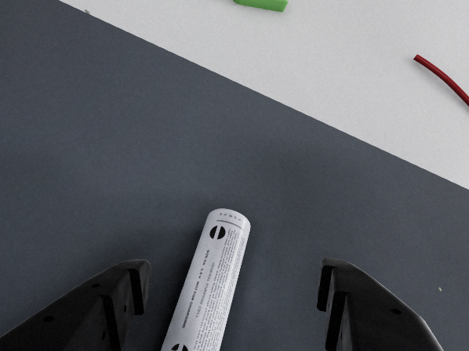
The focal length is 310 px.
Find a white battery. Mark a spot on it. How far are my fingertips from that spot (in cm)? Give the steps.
Where the fingertips would meet: pixel (218, 267), depth: about 7.5 cm
White battery: pixel (208, 269), depth: about 8.4 cm
Ahead = object depth - fingertip depth = 8.4 - 7.5 = 0.9 cm
Right of the fingertips: about -0.3 cm
Down from the fingertips: about 0.3 cm
Distance = sqrt(ahead^2 + right^2 + down^2) = sqrt(0.9^2 + (-0.3)^2 + 0.3^2) = 1.0 cm
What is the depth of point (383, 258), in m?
0.12
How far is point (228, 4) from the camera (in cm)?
17.7
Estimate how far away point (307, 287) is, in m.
0.11
